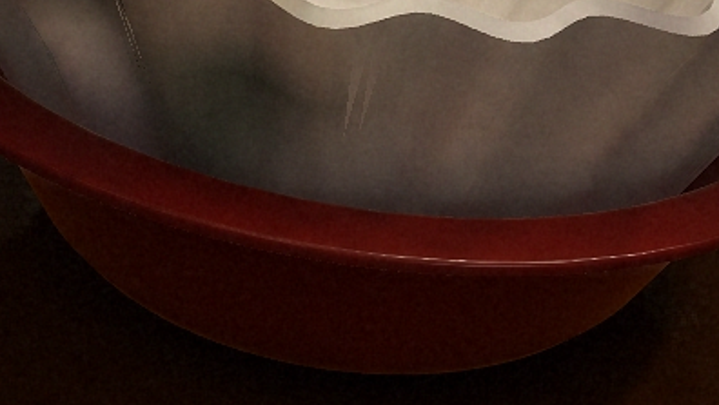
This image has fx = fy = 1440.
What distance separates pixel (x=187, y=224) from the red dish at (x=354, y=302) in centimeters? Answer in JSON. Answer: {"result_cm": 3.1}
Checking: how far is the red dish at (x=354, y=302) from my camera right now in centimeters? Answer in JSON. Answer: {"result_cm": 18.1}
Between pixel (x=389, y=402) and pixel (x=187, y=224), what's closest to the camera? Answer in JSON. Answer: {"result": "pixel (x=187, y=224)"}
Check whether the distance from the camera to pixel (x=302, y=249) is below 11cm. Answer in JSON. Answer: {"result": false}
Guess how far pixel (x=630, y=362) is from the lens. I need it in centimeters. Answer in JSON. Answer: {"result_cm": 21.7}
